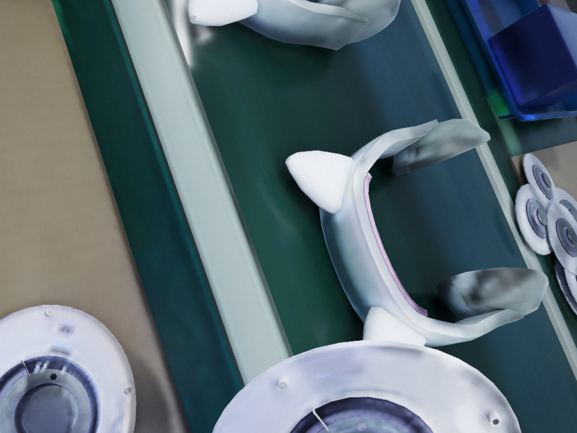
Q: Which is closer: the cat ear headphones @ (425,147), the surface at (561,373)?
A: The cat ear headphones @ (425,147) is in front.
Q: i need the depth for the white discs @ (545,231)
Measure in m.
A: Looks like 0.648m.
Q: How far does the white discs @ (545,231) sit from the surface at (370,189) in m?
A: Somewhere around 0.293m.
